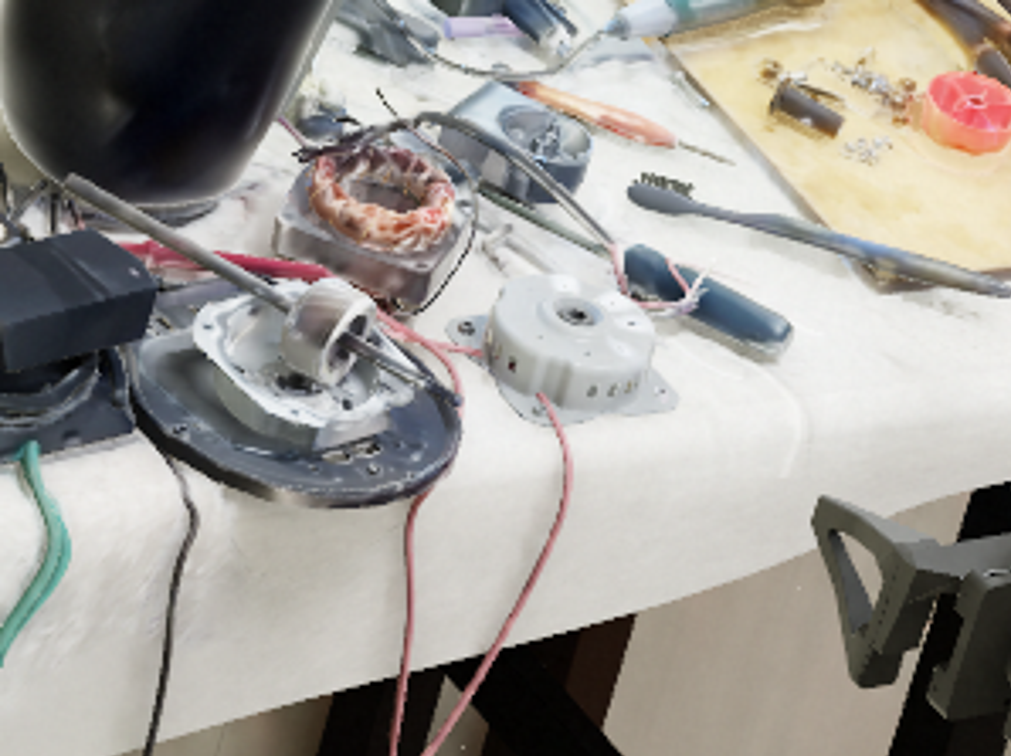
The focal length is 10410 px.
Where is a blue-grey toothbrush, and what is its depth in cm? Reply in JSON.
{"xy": [941, 272], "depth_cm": 467.4}
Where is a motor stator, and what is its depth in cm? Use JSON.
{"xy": [381, 194], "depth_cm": 458.7}
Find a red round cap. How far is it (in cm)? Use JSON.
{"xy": [992, 113], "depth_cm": 479.9}
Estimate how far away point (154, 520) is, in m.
4.39
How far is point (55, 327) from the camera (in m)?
4.36
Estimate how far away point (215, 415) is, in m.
4.44
